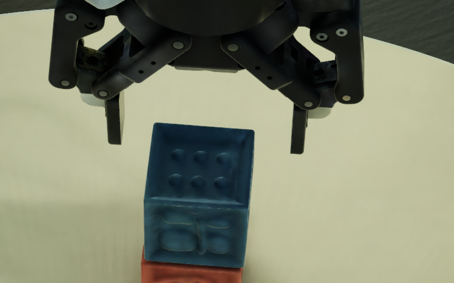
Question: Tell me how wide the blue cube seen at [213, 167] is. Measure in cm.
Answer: 5.5

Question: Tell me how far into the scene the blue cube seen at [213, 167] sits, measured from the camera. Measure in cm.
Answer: 90.5

